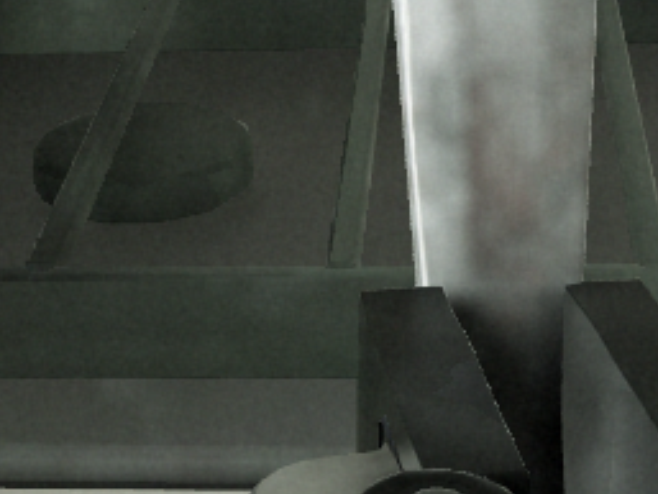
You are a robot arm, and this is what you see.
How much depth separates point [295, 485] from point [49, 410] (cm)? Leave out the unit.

44.5

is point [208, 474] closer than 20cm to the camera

No.

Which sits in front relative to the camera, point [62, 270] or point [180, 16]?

point [62, 270]

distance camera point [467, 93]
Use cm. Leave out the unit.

16.3

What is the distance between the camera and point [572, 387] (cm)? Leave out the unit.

16.2

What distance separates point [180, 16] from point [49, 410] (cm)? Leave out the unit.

31.8

